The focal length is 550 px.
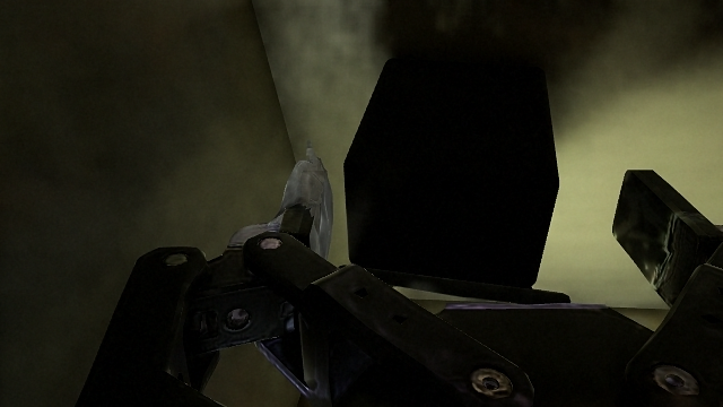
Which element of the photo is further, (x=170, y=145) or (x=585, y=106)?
(x=585, y=106)

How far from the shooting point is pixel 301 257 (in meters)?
0.111

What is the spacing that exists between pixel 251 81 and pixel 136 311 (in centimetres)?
13.4

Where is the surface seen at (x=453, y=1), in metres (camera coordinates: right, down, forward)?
(0.033, -0.073, 0.198)

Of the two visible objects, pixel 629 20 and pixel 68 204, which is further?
pixel 629 20

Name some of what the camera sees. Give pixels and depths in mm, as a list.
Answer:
- black block [475, 232]: 162 mm

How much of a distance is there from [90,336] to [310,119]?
0.136 metres

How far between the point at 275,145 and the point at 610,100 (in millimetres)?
135

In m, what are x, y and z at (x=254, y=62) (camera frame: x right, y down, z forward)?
(-0.042, -0.055, 0.216)

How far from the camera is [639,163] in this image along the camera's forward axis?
22.2 centimetres

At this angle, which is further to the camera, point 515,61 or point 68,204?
point 515,61

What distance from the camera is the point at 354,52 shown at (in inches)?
8.57

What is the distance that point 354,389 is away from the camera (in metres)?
0.086

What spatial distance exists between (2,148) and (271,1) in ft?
0.420

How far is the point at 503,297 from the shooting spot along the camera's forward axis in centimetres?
11.3

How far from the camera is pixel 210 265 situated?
11.9 centimetres

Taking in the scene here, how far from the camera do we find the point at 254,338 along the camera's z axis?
4.69 inches

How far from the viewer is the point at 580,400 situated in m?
0.082
